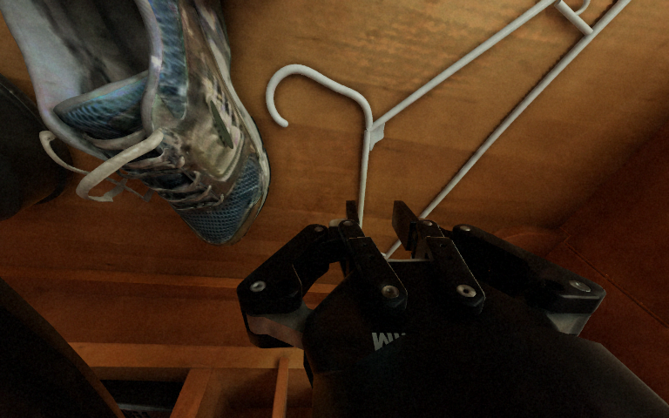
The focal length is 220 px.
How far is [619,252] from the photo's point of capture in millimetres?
264

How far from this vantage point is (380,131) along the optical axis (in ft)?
0.747

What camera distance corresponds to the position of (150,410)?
7.33 inches

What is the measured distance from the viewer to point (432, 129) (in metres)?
0.234

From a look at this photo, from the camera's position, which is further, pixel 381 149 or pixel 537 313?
pixel 381 149

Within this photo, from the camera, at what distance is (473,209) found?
0.302m

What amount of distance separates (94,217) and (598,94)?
592 millimetres

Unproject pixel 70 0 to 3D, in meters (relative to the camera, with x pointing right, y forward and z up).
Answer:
(-0.160, 0.134, 0.126)

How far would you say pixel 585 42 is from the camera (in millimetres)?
188

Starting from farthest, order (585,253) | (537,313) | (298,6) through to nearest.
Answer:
(585,253) → (298,6) → (537,313)

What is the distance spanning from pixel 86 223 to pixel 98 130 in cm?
26.2

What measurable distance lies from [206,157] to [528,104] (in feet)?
0.975

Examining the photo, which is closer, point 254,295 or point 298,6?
point 254,295

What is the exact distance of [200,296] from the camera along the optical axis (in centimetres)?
36.8

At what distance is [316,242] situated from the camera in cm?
11.3

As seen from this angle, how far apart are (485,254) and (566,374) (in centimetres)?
9.4

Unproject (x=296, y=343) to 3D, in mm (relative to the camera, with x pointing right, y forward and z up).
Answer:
(-13, 77, -47)
